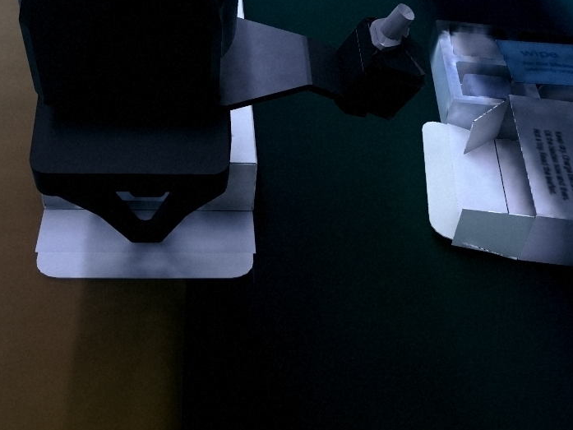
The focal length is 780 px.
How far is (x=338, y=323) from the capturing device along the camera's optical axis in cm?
35.4

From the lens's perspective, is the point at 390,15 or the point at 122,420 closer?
the point at 390,15

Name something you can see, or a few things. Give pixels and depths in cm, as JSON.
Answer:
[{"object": "packet", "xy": [541, 63], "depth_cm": 49.4}, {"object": "white carton", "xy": [552, 225], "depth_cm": 37.6}]

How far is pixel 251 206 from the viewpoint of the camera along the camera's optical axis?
1.314ft

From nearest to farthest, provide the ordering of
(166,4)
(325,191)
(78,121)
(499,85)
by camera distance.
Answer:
(166,4), (78,121), (325,191), (499,85)

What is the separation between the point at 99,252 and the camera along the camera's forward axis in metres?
0.369

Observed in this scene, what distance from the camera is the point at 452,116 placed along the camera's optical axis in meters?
0.465

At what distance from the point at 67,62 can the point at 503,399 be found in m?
0.224

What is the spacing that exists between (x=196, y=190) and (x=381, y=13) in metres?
0.360

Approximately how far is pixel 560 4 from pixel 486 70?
0.170 meters

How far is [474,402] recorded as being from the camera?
0.329 meters

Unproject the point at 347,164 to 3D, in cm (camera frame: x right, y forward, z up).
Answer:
(3.5, 44.2, 2.9)

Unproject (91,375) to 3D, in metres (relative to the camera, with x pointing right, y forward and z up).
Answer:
(-0.080, 0.319, -0.066)

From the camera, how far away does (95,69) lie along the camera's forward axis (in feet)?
0.762

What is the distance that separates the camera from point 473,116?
0.464m

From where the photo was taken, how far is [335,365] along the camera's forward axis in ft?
1.104

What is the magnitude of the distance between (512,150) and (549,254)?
0.310 ft

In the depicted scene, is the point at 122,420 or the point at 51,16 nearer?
the point at 51,16
